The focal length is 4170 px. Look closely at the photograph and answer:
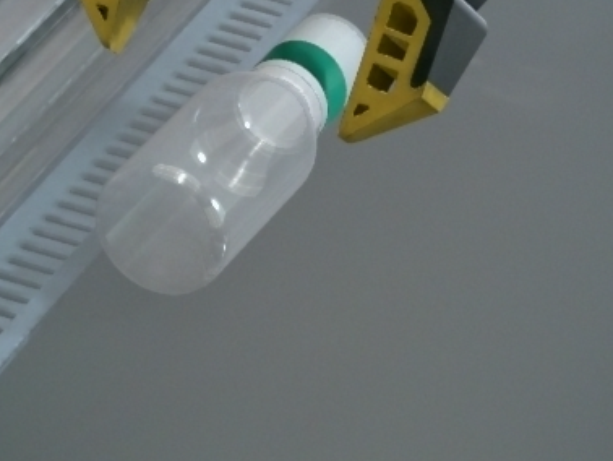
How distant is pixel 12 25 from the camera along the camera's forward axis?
5.371ft

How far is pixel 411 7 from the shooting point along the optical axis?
1.483m

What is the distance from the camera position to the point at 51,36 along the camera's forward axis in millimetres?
1632

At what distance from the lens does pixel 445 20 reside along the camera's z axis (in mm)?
1476

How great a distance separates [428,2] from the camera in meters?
1.477

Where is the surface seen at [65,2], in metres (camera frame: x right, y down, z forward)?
(-0.096, -0.091, 1.671)

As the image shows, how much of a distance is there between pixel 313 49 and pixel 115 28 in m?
0.075

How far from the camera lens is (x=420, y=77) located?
148.4 centimetres

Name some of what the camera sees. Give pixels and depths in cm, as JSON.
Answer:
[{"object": "clear plastic bottle", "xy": [206, 172], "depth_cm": 145.0}]

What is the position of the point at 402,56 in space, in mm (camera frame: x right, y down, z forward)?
(35, -64, 1521)

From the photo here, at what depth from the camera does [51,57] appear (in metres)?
1.618

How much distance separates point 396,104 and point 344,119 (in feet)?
0.069

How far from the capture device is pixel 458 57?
1.508 meters
